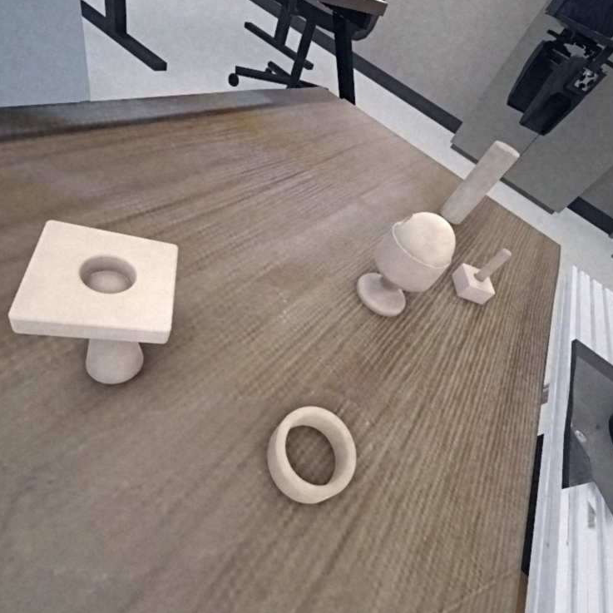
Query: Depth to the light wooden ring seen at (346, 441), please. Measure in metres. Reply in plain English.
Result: The depth of the light wooden ring seen at (346, 441) is 0.168 m.
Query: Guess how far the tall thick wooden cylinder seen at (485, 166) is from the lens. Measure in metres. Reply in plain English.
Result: Relative to the camera, the tall thick wooden cylinder seen at (485, 166) sits at a depth of 0.356 m.
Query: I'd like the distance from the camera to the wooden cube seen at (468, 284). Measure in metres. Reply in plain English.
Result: The distance between the lens and the wooden cube seen at (468, 284) is 0.301 m.
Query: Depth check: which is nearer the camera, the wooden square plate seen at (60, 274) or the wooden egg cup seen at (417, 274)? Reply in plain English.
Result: Checking the wooden square plate seen at (60, 274) against the wooden egg cup seen at (417, 274), the one with less depth is the wooden square plate.
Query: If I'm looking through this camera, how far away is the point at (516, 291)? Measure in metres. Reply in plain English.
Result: The distance between the camera and the point at (516, 291) comes out to 0.358 m.
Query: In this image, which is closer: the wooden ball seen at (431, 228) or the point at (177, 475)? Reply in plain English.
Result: Depth-wise, of the wooden ball seen at (431, 228) and the point at (177, 475), the nearer is the point at (177, 475).
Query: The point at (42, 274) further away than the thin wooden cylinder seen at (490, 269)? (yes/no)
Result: no
